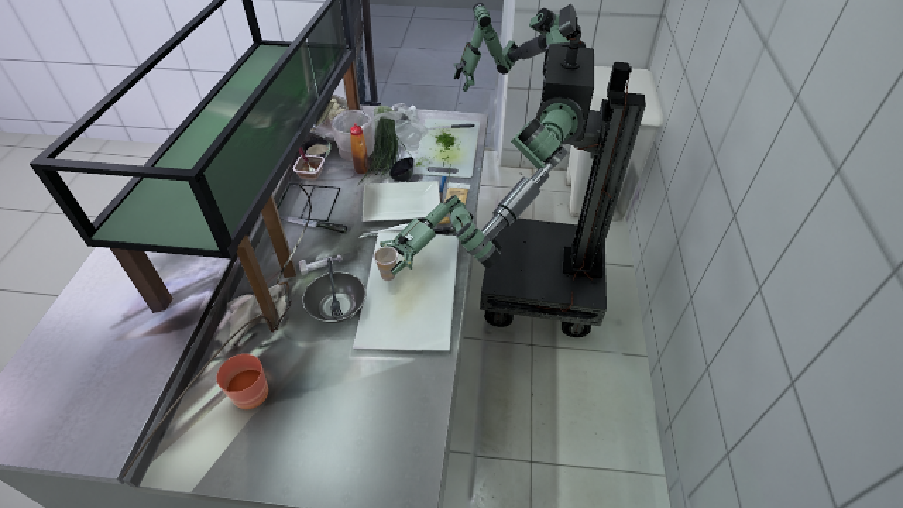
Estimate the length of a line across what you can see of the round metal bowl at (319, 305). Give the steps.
Real size ≈ 19.0 cm
Opposite edges: (314, 317), (355, 275)
Apparent size = √((355 - 314)² + (317 - 275)²) = 59 px
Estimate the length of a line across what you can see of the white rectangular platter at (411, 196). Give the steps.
Real size ≈ 30.0 cm
Opposite edges: (362, 202), (439, 199)
Apparent size = √((439 - 362)² + (202 - 199)²) = 77 px
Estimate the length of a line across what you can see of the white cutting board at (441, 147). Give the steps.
Real size ≈ 24.8 cm
Opposite edges: (419, 145), (475, 150)
Apparent size = √((475 - 419)² + (150 - 145)²) = 56 px
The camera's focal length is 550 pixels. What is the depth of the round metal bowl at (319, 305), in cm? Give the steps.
Distance = focal length × real size / apparent size = 550 × 19.0 / 59 = 177.1 cm
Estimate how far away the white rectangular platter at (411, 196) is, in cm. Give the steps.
Distance = focal length × real size / apparent size = 550 × 30.0 / 77 = 214.3 cm
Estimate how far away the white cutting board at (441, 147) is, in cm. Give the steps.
Distance = focal length × real size / apparent size = 550 × 24.8 / 56 = 243.6 cm
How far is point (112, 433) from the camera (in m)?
1.487
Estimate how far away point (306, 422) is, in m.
1.559
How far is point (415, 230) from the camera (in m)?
1.841
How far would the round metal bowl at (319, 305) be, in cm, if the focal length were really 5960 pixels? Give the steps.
Distance = focal length × real size / apparent size = 5960 × 19.0 / 59 = 1919.3 cm
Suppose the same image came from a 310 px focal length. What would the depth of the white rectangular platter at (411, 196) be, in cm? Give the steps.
Distance = focal length × real size / apparent size = 310 × 30.0 / 77 = 120.8 cm
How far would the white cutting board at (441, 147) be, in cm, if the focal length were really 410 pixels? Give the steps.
Distance = focal length × real size / apparent size = 410 × 24.8 / 56 = 181.6 cm
